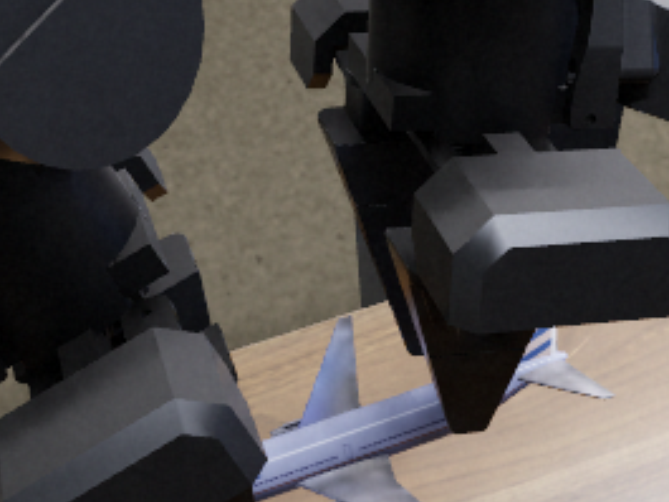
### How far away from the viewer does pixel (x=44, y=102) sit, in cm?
33.6 centimeters

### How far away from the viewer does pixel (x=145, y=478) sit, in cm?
38.3 centimeters

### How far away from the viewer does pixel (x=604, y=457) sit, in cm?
77.2 centimeters

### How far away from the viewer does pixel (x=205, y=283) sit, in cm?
180.7 centimeters

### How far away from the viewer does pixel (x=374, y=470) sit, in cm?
49.7 centimeters

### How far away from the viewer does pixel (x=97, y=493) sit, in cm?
38.2 centimeters

